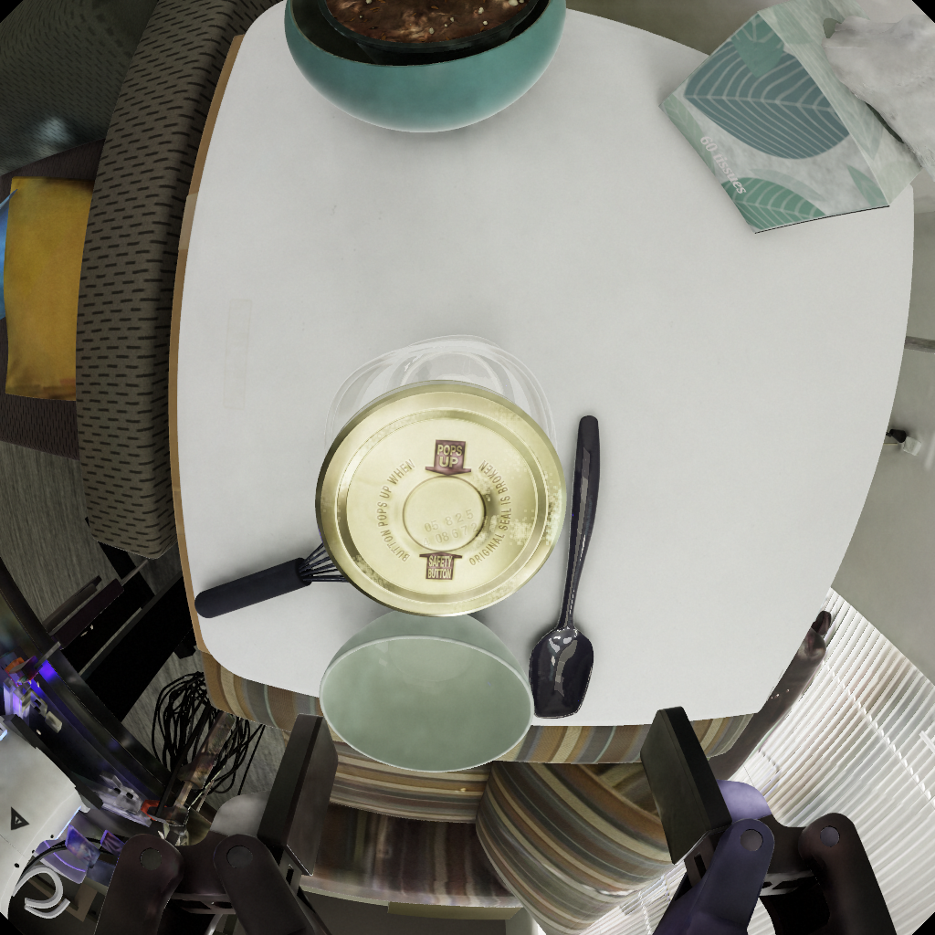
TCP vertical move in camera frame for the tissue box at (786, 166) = up
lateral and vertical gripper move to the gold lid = left 1.1 centimetres / up 4.7 centimetres
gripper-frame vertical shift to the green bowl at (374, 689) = down 18.0 centimetres
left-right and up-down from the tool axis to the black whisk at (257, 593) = left 16.0 centimetres / down 8.4 centimetres
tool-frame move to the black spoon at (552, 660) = right 6.4 centimetres / down 16.3 centimetres / forward 18.8 centimetres
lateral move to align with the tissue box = right 17.5 centimetres
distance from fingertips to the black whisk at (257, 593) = 24.5 centimetres
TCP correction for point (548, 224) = right 4.4 centimetres / up 16.3 centimetres
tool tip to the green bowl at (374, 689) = 26.0 centimetres
